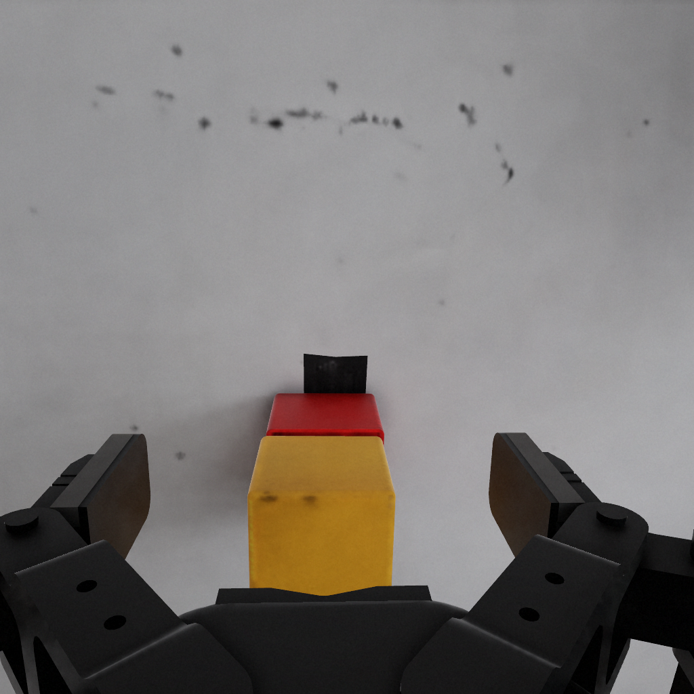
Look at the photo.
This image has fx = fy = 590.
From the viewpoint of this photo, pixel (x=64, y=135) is 244 mm away.
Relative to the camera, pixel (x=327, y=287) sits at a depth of 265 mm.
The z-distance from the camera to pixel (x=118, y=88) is 240 mm.
